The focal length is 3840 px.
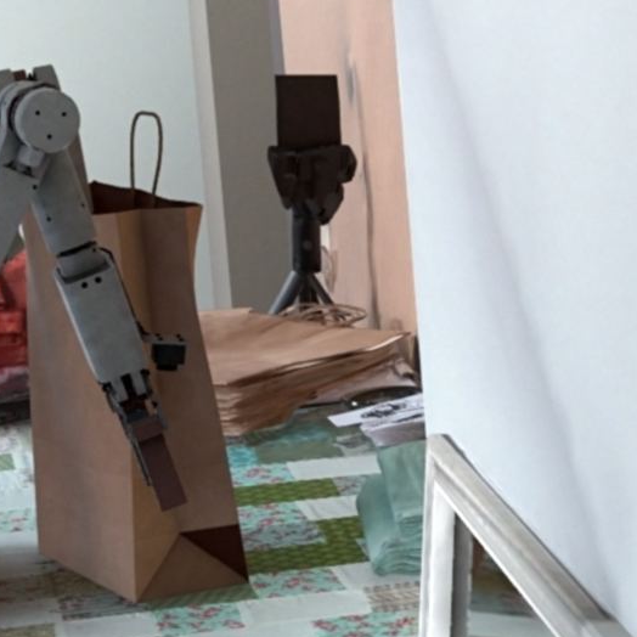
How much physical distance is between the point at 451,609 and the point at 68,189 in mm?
552

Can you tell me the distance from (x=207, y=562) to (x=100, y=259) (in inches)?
16.12

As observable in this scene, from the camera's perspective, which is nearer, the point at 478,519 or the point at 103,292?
the point at 478,519

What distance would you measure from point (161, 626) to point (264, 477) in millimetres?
522

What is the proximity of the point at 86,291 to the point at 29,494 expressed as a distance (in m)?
0.800

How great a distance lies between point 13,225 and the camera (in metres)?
2.835

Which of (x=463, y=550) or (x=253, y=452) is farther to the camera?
(x=253, y=452)

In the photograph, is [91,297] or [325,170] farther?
[325,170]

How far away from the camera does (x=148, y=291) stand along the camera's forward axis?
10.518ft

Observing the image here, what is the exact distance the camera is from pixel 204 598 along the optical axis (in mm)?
3200

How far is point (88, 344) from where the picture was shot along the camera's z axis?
287.9 centimetres

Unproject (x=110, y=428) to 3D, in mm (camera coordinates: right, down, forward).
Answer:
(-173, 91, 3187)

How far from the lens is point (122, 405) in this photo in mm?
2908

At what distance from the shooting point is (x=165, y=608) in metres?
3.179

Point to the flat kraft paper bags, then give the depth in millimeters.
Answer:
(240, 344), 4040 millimeters

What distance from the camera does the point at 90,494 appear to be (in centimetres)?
325.4

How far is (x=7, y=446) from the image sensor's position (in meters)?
3.853

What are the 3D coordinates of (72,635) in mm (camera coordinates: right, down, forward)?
(-200, 258, 3118)
